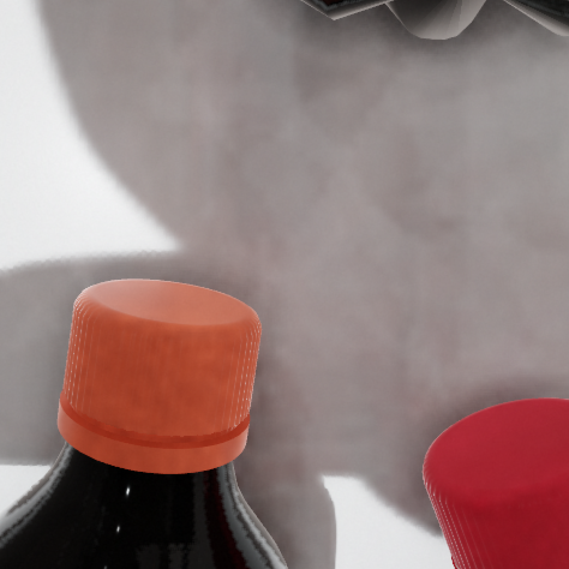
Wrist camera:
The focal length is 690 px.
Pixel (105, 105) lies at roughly 13 cm from the camera.
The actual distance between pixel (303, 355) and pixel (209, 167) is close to 4 cm.
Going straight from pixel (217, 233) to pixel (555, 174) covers 7 cm.
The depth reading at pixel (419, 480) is 15 cm.
